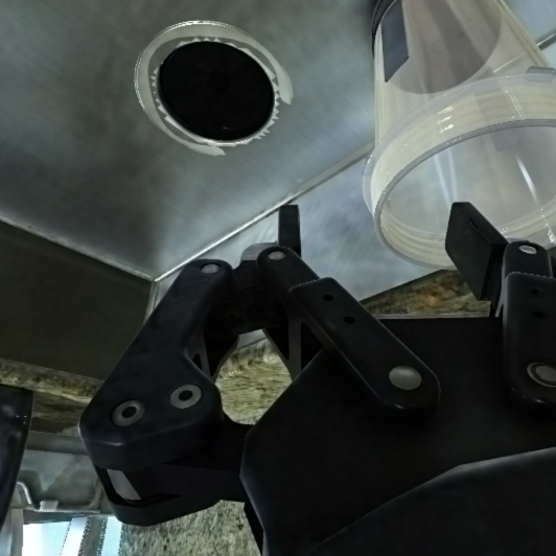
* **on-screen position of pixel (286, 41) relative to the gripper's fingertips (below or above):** Above.
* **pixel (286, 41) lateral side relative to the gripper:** Left.
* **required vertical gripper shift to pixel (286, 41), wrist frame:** Up by 2.3 inches.
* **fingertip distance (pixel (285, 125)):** 7.6 inches.
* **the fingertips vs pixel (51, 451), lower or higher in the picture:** Higher.
